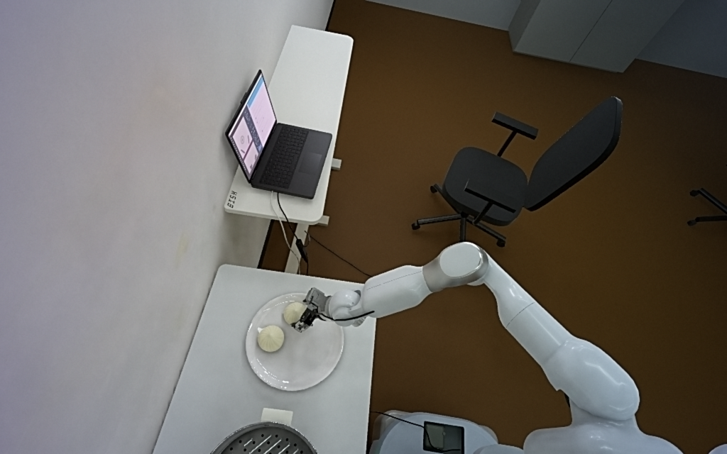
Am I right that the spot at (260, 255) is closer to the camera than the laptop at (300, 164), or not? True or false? False
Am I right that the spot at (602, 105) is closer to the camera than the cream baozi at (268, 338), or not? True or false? False
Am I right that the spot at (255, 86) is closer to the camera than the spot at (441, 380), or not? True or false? True
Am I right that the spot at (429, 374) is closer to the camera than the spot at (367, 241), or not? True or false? True
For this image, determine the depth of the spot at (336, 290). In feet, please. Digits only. 4.4
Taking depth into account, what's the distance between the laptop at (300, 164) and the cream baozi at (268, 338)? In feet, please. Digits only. 2.1
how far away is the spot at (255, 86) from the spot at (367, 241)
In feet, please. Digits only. 4.1
